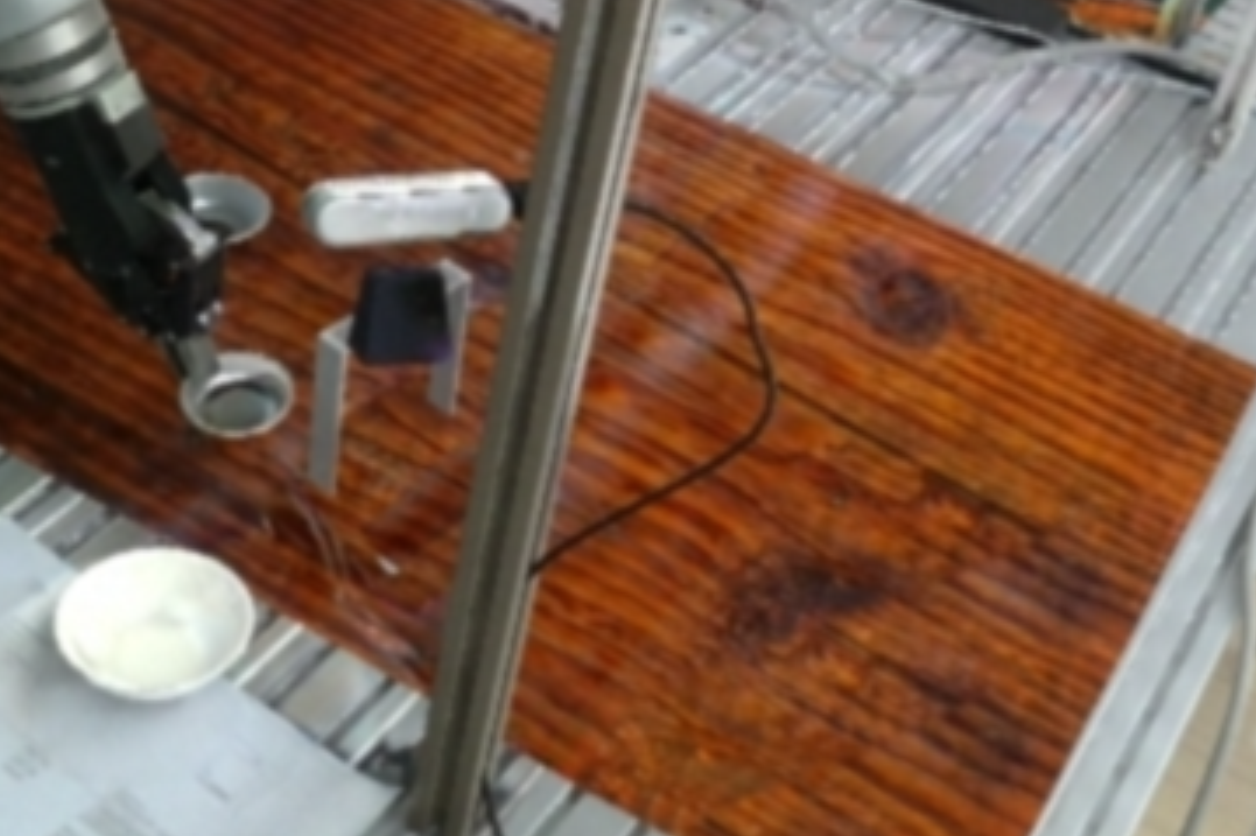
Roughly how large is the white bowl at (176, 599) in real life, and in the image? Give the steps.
Real size ~ 9.9 cm
Edges: (56, 624), (251, 624)
Size in the image = 251 - 56 = 195 px
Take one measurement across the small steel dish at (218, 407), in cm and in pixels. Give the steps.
Real size ~ 6.6 cm
Edges: (178, 397), (293, 397)
Size in the image = 293 - 178 = 115 px
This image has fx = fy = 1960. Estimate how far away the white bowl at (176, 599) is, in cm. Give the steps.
Depth = focal length * real size / size in the image = 1960 * 9.9 / 195 = 99.5 cm
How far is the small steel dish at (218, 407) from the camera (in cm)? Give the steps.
Depth = focal length * real size / size in the image = 1960 * 6.6 / 115 = 112.5 cm
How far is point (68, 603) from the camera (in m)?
1.04
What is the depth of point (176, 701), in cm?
104.0
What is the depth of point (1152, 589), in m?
1.25
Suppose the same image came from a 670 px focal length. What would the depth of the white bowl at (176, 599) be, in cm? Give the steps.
Depth = focal length * real size / size in the image = 670 * 9.9 / 195 = 34.0 cm
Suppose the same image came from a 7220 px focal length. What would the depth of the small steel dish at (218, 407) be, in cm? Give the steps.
Depth = focal length * real size / size in the image = 7220 * 6.6 / 115 = 414.4 cm
